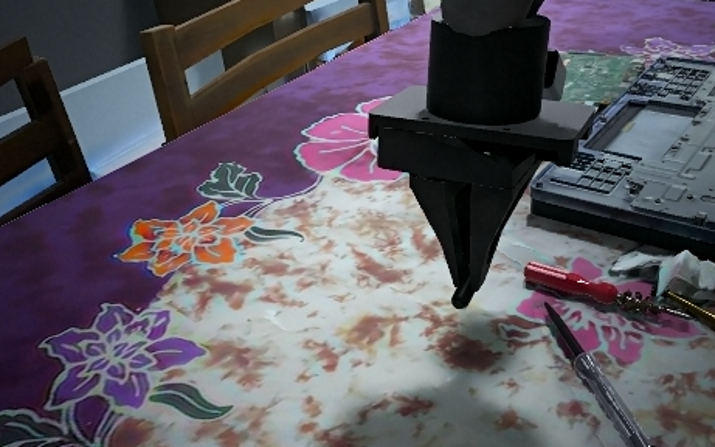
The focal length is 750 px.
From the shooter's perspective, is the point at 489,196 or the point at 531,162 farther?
the point at 531,162

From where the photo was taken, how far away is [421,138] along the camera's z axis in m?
0.367

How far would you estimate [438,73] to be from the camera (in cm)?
36.0

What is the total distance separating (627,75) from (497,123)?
1.485ft

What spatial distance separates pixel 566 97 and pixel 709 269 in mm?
297

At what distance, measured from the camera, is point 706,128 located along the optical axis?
0.610m

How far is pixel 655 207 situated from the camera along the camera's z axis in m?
0.517

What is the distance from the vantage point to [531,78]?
1.156 ft

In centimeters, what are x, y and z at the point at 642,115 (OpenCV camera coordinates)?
(25.3, -9.5, 66.7)

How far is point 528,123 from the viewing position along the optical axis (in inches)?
14.13

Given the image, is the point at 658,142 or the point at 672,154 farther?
the point at 658,142

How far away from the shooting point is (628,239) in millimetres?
530

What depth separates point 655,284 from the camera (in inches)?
18.60

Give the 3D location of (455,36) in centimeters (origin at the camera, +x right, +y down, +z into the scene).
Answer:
(4.5, -8.6, 34.6)

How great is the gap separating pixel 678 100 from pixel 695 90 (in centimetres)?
2.1

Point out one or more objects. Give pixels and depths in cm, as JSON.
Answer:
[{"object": "red handled screwdriver", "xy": [557, 275], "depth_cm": 48.4}, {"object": "clear handled thin screwdriver", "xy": [638, 438], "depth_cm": 36.8}, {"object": "crumpled white tissue", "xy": [669, 269], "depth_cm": 47.3}]

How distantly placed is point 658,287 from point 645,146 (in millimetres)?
186

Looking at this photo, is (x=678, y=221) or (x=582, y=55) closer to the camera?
(x=678, y=221)
